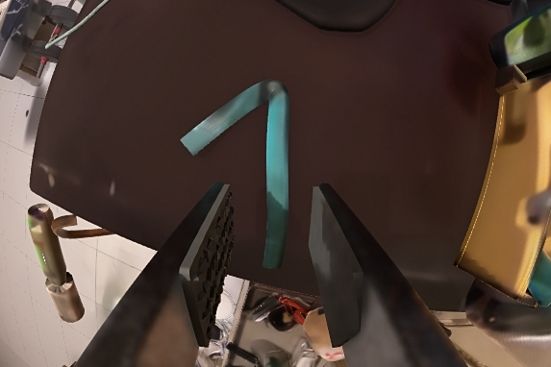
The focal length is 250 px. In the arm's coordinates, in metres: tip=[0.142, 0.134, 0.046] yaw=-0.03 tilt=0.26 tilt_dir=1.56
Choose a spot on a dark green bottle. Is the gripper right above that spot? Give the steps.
Dark green bottle: at (510, 48)
Where the gripper would land: (271, 203)
Error right in the image ~ 0.175 m
Error up in the image ~ 0.114 m
Image right, in the arm's axes = (cos(yaw), sin(yaw)) = (cos(-0.03), sin(-0.03)) = (1.000, -0.030)
Image up, in the arm's axes = (-sin(yaw), cos(yaw)) = (0.030, 1.000)
Move = error right * image right + error up * image up = 0.175 * (1.000, -0.030) + 0.114 * (0.030, 1.000) = (0.178, 0.109) m
New position = tip + move = (0.142, 0.134) + (0.178, 0.109) = (0.320, 0.243) m
Length of the move = sqrt(0.178**2 + 0.109**2) = 0.209 m
Lined up (within 0.02 m)? 0.209 >= 0.02, so no
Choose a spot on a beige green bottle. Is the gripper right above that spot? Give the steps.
Beige green bottle: at (56, 281)
Where the gripper would land: (271, 203)
Error right in the image ~ -0.190 m
Error up in the image ~ -0.081 m
Image right, in the arm's axes = (cos(yaw), sin(yaw)) = (cos(-0.03), sin(-0.03)) = (1.000, -0.030)
Image up, in the arm's axes = (-sin(yaw), cos(yaw)) = (0.030, 1.000)
Move = error right * image right + error up * image up = -0.190 * (1.000, -0.030) + (-0.081) * (0.030, 1.000) = (-0.192, -0.075) m
New position = tip + move = (0.142, 0.134) + (-0.192, -0.075) = (-0.050, 0.059) m
Length of the move = sqrt((-0.192)**2 + (-0.075)**2) = 0.206 m
Lined up (within 0.02 m)? 0.206 >= 0.02, so no
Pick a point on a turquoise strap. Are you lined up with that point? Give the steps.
Turquoise strap: at (273, 157)
Where the gripper would land: (271, 203)
Error right in the image ~ 0.000 m
Error up in the image ~ 0.023 m
Image right, in the arm's axes = (cos(yaw), sin(yaw)) = (cos(-0.03), sin(-0.03)) = (1.000, -0.030)
Image up, in the arm's axes = (-sin(yaw), cos(yaw)) = (0.030, 1.000)
Move = error right * image right + error up * image up = 0.000 * (1.000, -0.030) + 0.023 * (0.030, 1.000) = (0.001, 0.023) m
New position = tip + move = (0.142, 0.134) + (0.001, 0.023) = (0.143, 0.157) m
Length of the move = sqrt(0.001**2 + 0.023**2) = 0.023 m
Lined up (within 0.02 m)? 0.023 >= 0.02, so no
